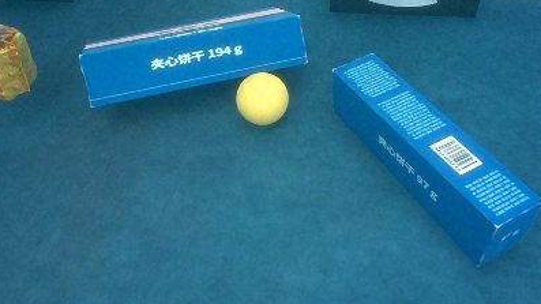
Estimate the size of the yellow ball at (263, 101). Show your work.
Physical span ≈ 4.9 cm
Opposite edges: (250, 75), (274, 122)
Apparent span = sqrt((274 - 250)^2 + (122 - 75)^2) = 53 px
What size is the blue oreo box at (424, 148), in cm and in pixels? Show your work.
Physical span ≈ 20.7 cm
Opposite edges: (342, 65), (518, 242)
Apparent span = sqrt((518 - 342)^2 + (242 - 65)^2) = 250 px
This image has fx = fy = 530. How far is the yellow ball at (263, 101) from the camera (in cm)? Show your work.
Distance from the camera = focal length * physical span / apparent span = 530 * 4.9 / 53 = 49.0 cm
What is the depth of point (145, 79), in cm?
48.0
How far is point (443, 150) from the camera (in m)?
0.41
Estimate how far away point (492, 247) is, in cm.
38.0
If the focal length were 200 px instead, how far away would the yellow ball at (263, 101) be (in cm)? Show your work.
Distance from the camera = focal length * physical span / apparent span = 200 * 4.9 / 53 = 18.5 cm
